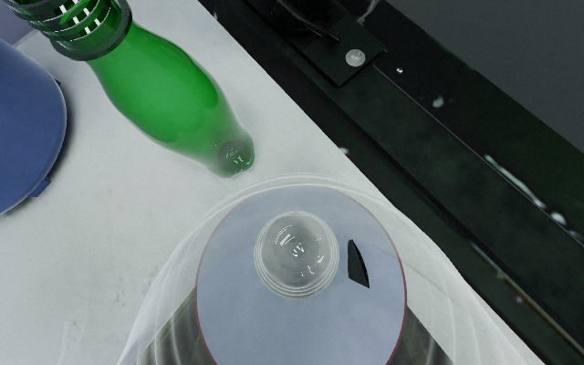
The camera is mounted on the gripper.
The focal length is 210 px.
* **larger camera distance the surface at column 367, row 258 or the surface at column 312, row 302:** the surface at column 312, row 302
* **far object the green plastic bottle located at column 192, row 96 vs the surface at column 379, row 2:** the surface at column 379, row 2
* **spatial distance the surface at column 74, row 302 to the green plastic bottle located at column 192, row 96:** 10.2 in
* **the surface at column 45, row 86 distance from viewpoint:** 8.9 in
